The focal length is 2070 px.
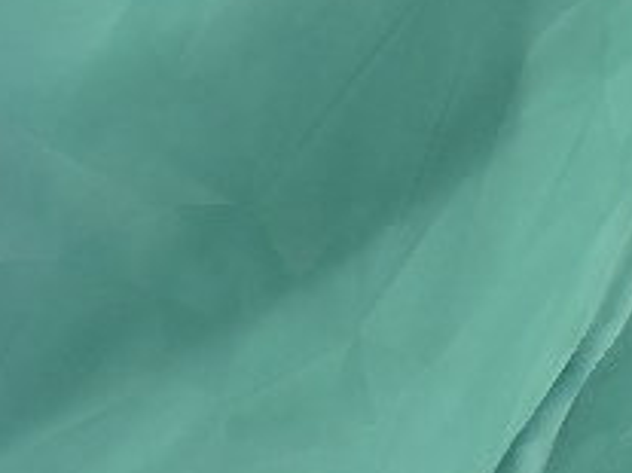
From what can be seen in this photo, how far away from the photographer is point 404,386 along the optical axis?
145 millimetres

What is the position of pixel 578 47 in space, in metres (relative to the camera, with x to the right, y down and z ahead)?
(0.018, -0.013, 0.141)

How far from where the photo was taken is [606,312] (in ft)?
0.589

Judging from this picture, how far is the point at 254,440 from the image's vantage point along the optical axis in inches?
5.21

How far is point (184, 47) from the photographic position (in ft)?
0.336

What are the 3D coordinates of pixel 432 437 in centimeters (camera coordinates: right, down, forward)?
(0.9, 1.5, 15.6)

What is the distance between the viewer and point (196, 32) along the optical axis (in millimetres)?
103

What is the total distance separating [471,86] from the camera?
131 mm

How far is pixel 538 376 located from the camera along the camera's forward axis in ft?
0.551

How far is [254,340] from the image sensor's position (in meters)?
0.125

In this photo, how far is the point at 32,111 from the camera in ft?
0.316
